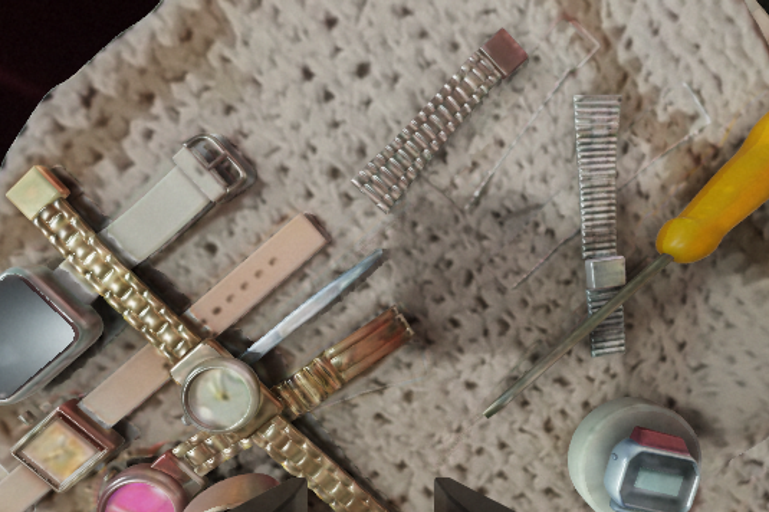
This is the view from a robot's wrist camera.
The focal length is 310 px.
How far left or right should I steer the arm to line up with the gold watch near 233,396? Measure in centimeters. Left 5.5 centimeters
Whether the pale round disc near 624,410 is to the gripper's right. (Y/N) Y
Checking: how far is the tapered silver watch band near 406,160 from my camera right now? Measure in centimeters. About 12.9 centimeters
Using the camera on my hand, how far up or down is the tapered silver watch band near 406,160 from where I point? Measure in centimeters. Up 10.4 centimeters
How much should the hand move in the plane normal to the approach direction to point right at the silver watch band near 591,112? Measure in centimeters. Right 9.3 centimeters / up 12.4 centimeters
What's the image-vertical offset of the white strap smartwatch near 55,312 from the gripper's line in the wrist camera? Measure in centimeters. Up 4.2 centimeters
